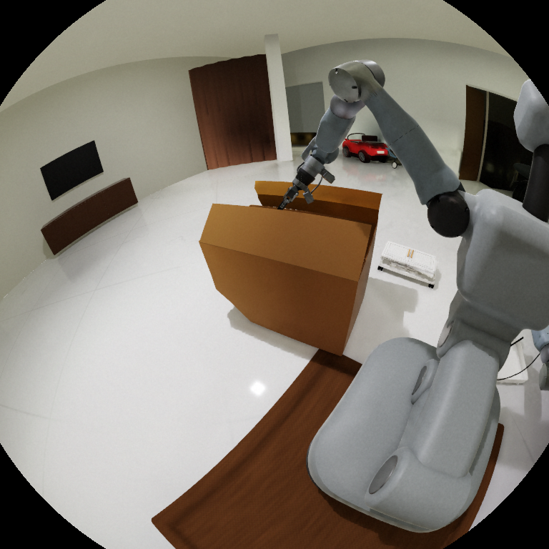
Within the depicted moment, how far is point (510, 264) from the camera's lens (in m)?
0.243

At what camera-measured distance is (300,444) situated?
2.122 feet

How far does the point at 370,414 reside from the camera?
0.482 metres

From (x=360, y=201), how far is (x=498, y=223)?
68.0 centimetres

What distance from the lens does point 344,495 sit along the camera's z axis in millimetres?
331

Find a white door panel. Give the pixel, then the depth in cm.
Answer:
[395, 249], 131.6 cm

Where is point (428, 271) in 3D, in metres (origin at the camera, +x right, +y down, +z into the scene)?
(0.933, -0.019, 1.121)

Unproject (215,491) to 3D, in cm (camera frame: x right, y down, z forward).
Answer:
(-21.4, 78.7, 50.9)

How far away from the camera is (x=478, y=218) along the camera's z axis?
28.9 cm

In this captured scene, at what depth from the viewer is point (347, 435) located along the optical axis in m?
0.453

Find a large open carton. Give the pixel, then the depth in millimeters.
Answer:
(306, 291), 782 millimeters

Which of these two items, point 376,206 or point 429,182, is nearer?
point 429,182

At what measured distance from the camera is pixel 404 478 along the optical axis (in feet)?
0.726

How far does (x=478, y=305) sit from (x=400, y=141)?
0.387 meters

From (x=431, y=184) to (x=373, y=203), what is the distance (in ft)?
1.784

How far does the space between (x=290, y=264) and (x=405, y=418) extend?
1.986ft

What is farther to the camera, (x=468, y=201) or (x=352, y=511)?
(x=352, y=511)

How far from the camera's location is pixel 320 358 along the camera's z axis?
36.73 inches

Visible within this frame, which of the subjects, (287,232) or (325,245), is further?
(287,232)
